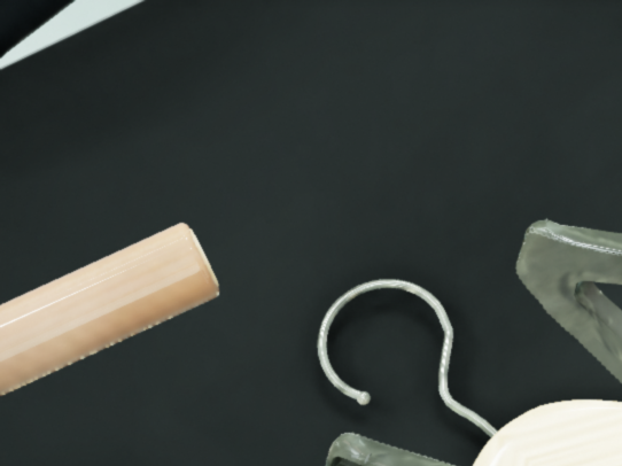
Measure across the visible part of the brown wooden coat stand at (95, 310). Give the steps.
True size ≈ 1.7 cm
Edge pixels: (77, 269), (112, 345)
Size in pixels = √((112 − 77)² + (345 − 269)²) = 84 px
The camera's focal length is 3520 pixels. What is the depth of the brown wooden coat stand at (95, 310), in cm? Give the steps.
Distance from the camera = focal length × true size ÷ size in pixels = 3520 × 1.7 ÷ 84 = 71.2 cm
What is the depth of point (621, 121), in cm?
132.2
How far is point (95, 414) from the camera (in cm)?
129.2
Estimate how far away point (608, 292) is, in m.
1.291
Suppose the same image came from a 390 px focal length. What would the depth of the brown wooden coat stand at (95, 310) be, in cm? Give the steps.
Distance from the camera = focal length × true size ÷ size in pixels = 390 × 1.7 ÷ 84 = 7.9 cm
